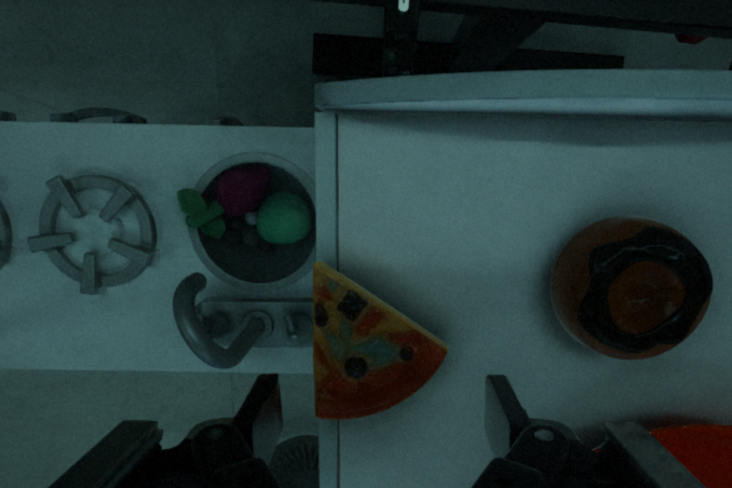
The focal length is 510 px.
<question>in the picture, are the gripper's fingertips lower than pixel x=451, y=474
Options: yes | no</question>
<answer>no</answer>
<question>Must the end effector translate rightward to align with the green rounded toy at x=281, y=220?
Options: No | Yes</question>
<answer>No</answer>
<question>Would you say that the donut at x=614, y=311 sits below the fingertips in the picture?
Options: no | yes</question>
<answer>no</answer>
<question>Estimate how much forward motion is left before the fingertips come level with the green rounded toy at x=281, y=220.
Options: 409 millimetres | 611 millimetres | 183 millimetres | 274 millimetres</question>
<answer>409 millimetres</answer>
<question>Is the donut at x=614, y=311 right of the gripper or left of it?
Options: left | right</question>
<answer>right</answer>
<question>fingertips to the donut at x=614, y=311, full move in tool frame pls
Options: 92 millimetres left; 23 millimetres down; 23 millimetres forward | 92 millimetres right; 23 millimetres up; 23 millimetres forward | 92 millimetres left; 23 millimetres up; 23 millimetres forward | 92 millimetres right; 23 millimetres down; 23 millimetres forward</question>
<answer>92 millimetres right; 23 millimetres up; 23 millimetres forward</answer>
